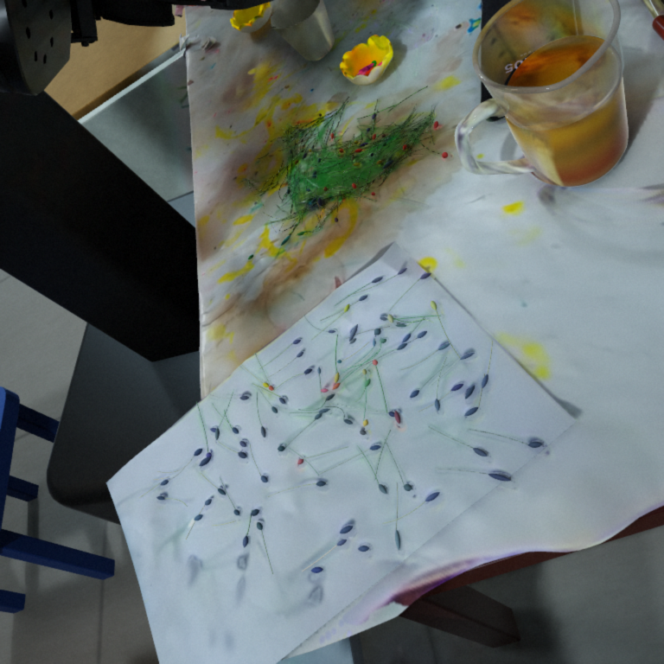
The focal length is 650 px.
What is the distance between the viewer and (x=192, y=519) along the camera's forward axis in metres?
0.460

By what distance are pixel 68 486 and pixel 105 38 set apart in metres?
1.017

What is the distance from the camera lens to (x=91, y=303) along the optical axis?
872 mm

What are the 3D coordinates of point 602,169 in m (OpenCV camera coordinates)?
(0.178, -0.107, 0.427)

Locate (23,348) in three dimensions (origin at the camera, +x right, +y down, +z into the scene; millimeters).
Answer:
(-808, 44, 1698)

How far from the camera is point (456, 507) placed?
0.369 m

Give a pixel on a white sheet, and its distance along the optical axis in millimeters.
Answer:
[322,374], 469 millimeters

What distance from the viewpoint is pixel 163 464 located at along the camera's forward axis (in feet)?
1.638

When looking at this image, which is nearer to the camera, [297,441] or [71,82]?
[297,441]

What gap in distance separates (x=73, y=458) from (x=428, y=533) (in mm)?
782

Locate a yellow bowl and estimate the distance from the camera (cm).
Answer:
[383,52], 61.5 cm

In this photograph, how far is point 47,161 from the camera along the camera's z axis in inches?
29.07

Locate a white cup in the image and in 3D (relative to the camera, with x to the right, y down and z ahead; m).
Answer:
[310,19], at (-0.021, -0.306, 0.634)

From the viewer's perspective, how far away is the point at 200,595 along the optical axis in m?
0.423

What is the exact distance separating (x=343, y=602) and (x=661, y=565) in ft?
1.886

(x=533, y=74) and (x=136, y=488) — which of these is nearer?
(x=533, y=74)

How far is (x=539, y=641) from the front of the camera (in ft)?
2.635

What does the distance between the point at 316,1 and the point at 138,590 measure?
3.224ft

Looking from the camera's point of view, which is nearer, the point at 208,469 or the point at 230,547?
the point at 230,547

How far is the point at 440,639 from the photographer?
86.0 centimetres
